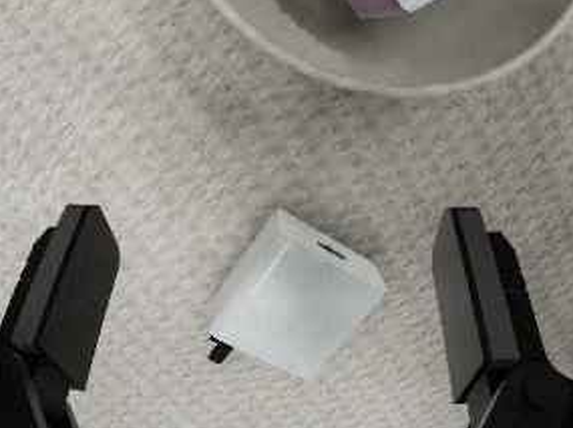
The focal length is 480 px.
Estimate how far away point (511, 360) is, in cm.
7.2
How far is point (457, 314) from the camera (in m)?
0.09
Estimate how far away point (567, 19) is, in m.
0.12
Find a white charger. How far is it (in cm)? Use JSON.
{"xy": [286, 280], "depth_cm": 16.4}
